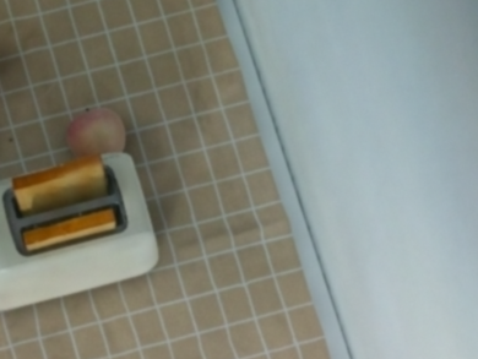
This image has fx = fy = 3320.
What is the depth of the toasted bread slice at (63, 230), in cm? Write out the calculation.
Real size ≈ 11.4 cm
Edges: (24, 241), (115, 217)
Apparent size = √((115 - 24)² + (241 - 217)²) = 94 px
Depth = focal length × real size / apparent size = 3320 × 11.4 / 94 = 402.6 cm
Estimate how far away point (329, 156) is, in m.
4.013
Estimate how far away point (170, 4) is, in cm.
440.4
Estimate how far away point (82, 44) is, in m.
4.381
